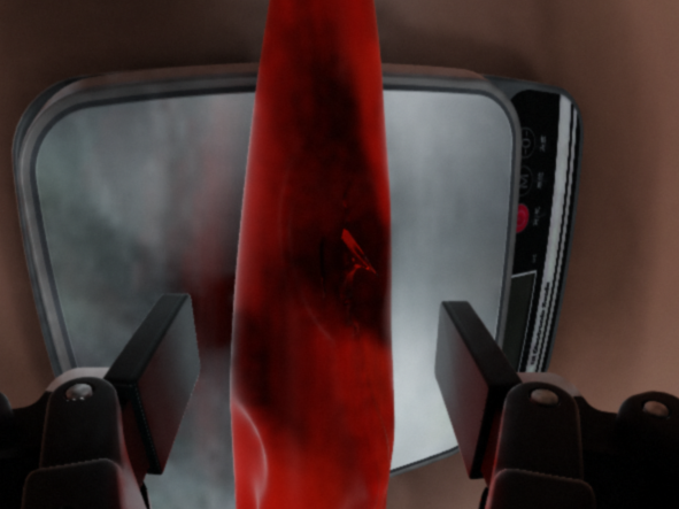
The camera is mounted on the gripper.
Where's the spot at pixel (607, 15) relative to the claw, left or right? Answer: Right.
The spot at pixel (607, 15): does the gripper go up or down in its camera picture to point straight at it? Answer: Up.
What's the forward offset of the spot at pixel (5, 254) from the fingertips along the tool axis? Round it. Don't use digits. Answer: One inch.
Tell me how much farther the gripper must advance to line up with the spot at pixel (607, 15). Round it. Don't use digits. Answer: Four inches.
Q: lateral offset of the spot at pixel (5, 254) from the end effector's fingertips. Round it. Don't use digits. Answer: Four inches to the left.
